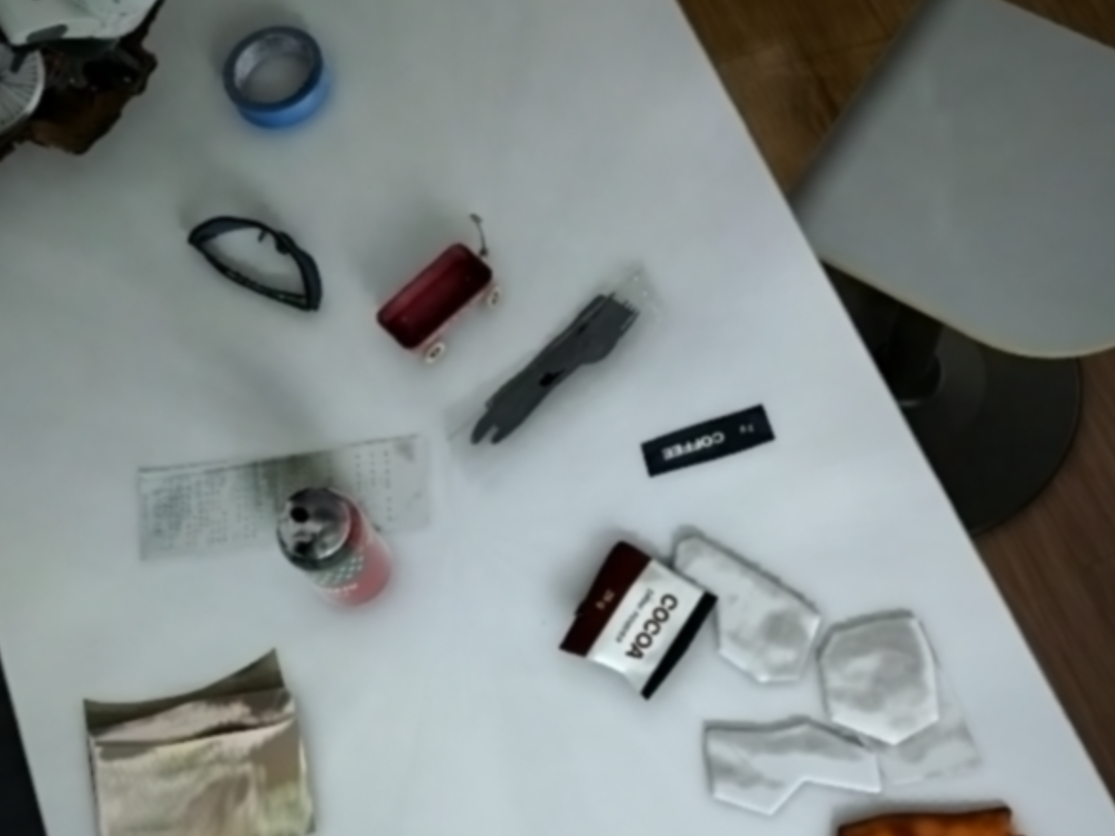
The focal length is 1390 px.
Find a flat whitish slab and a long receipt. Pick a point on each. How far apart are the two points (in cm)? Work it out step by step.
Flat whitish slab: at (876, 694), depth ≈ 104.9 cm
Long receipt: at (399, 487), depth ≈ 115.3 cm
Gap in the image plane ≈ 40.7 cm
Depth gap = 115.3 − 104.9 = 10.4 cm
Distance = √(gap in the image plane² + depth gap²) = √(40.7² + 10.4²) = 42.0 cm
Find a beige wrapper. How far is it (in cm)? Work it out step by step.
Location: (147, 785)
Opposite edges: (93, 791), (301, 741)
Size in pixels = √((301 − 93)² + (791 − 741)²) = 214 px
Actual size ≈ 16.9 cm
Depth = focal length × actual size ÷ size in pixels = 1390 × 16.9 ÷ 214 = 109.8 cm
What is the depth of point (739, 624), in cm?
108.0
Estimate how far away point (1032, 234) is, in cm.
136.9
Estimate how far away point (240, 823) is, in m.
1.072
